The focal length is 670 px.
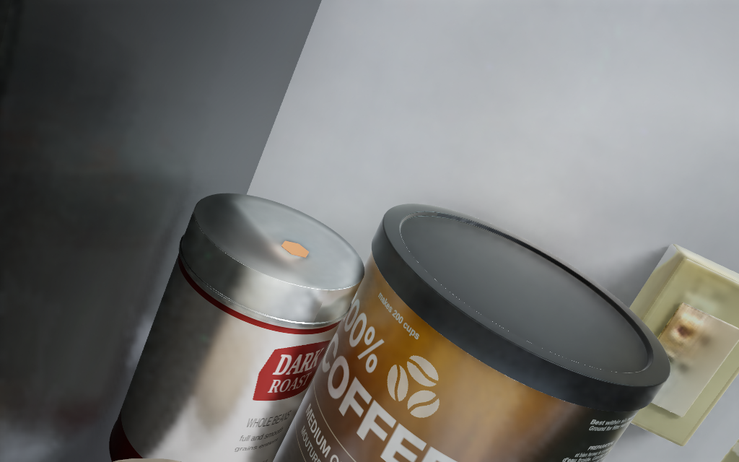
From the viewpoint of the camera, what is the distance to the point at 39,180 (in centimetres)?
18.3

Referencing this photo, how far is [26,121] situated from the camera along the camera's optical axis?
0.164 meters

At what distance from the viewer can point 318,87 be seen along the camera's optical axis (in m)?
0.458

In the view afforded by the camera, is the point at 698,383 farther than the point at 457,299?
Yes

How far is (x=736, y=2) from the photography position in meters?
0.406

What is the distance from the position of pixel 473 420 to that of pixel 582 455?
57 millimetres

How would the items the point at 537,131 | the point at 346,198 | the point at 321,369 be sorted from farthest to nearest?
the point at 346,198
the point at 537,131
the point at 321,369

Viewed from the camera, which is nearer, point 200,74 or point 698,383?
point 200,74

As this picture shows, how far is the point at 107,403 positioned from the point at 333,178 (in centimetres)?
20.7

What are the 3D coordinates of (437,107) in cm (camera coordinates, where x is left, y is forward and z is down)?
(-4.6, 45.1, -8.2)

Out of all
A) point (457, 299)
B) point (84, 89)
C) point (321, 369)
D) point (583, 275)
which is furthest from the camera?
point (583, 275)

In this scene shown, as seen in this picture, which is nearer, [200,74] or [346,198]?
[200,74]

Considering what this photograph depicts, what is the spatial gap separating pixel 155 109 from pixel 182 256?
92mm

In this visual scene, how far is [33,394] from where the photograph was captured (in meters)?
0.251

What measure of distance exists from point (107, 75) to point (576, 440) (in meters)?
0.241

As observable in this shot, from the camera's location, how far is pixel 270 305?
29.8 cm

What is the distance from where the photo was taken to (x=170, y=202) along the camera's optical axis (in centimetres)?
31.0

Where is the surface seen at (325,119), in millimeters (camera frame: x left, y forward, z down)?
(31, 464, -77)

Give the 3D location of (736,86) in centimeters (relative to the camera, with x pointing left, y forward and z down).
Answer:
(-22.9, 42.0, -9.0)

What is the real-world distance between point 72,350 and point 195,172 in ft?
0.333

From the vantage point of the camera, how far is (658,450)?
1.650ft

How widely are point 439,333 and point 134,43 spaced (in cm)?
17.0

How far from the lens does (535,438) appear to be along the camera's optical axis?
0.964 ft
